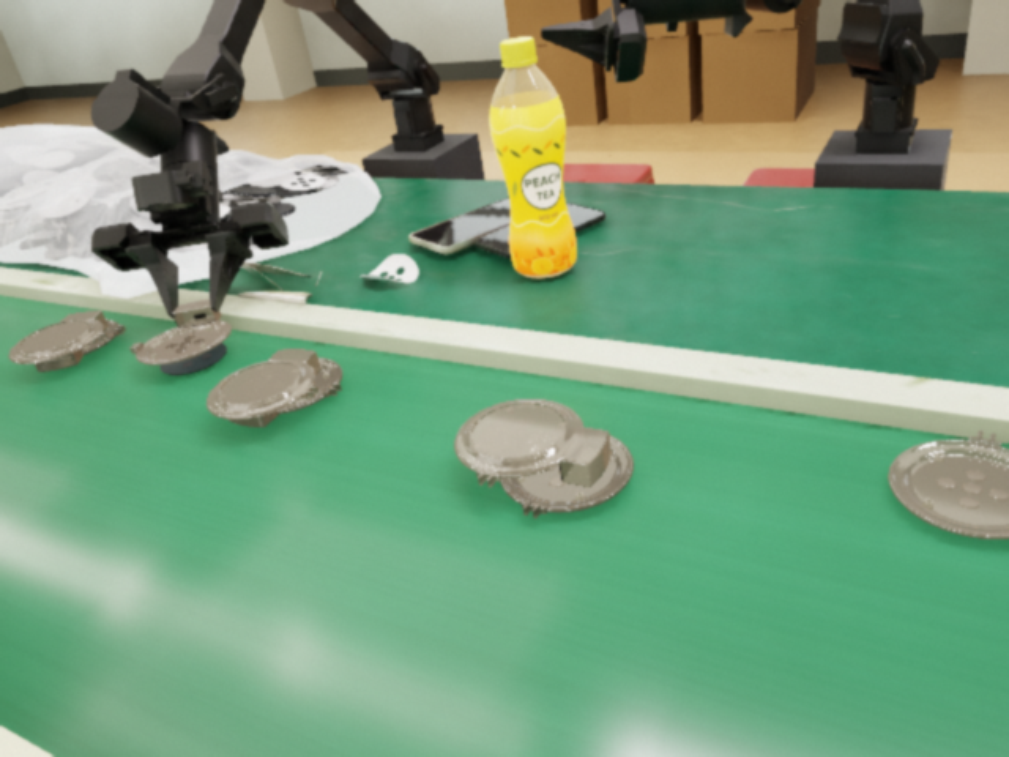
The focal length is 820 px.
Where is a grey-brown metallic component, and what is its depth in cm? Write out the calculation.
Location: (68, 335)
Edge pixels: (7, 357), (105, 321)
Apparent size = sqrt((105 - 7)**2 + (357 - 321)**2) = 104 px
Actual size ~ 10.1 cm
Depth = focal length * actual size / apparent size = 820 * 10.1 / 104 = 79.6 cm
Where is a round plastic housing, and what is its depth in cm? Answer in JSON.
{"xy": [188, 335], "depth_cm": 81.6}
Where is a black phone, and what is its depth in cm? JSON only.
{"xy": [453, 240], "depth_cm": 90.2}
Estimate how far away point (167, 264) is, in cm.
84.5
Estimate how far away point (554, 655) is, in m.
0.433
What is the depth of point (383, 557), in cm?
51.7
